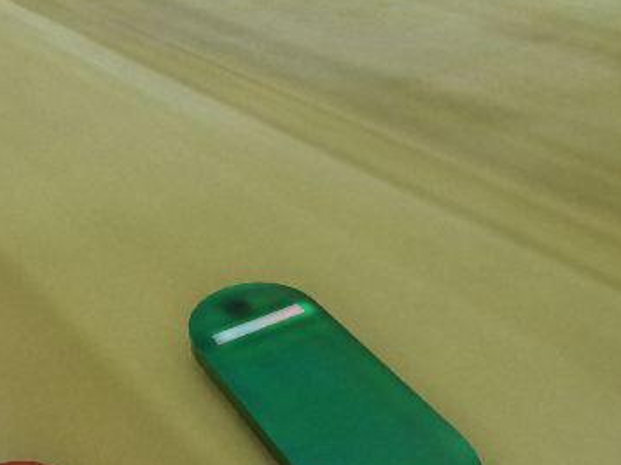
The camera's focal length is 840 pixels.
(1) Given the point at [548, 387] and the point at [2, 284], return the one closer to the camera. Reply in plain English.
Solution: the point at [548, 387]
(2) Given the green key tag located at [373, 434] and the point at [301, 217], return the one closer to the camera. Reply in plain English.
Solution: the green key tag located at [373, 434]
(3) Given the point at [188, 119] and the point at [460, 397], return the one closer to the camera. Reply in plain English.
Solution: the point at [460, 397]
(4) Checking: how far is the point at [254, 385] from my camera right now? Reply in plain English.
Solution: Looks like 0.125 m.
(5) Range to the point at [27, 451]? Reply in plain English.
Solution: The point at [27, 451] sits about 0.120 m away.
(6) Using depth, how far is the point at [27, 451] from the green key tag located at [373, 434]? Reply in plain English.
Solution: They're about 0.050 m apart.
